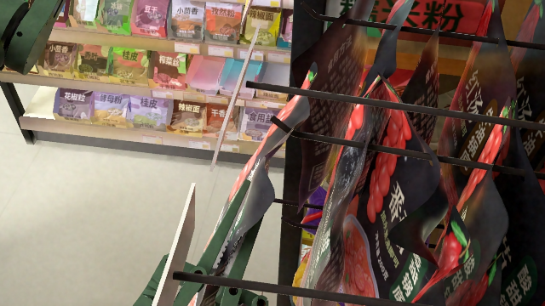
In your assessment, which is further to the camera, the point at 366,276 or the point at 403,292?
the point at 366,276

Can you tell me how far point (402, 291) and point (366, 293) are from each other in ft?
0.205

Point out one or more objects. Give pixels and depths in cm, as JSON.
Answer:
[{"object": "food packet", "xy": [461, 243], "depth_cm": 34.1}]

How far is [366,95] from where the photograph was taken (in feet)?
1.417

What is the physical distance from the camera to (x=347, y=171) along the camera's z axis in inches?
16.02

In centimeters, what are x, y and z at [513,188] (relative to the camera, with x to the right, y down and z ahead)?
(16.9, 2.5, 39.8)

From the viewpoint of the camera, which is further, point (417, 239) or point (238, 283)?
point (417, 239)

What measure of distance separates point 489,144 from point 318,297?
0.795ft

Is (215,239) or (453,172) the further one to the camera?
(453,172)

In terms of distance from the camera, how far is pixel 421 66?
0.462 m

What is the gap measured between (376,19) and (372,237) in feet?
0.801

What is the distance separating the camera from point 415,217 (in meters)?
0.343

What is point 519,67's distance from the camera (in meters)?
0.537

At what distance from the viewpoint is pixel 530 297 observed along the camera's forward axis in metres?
0.370

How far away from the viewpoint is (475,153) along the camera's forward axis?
0.495 meters

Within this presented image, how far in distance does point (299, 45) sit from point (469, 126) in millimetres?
196

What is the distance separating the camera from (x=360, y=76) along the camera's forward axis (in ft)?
1.967

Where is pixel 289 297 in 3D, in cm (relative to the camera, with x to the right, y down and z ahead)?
(3.0, 26.3, 102.7)
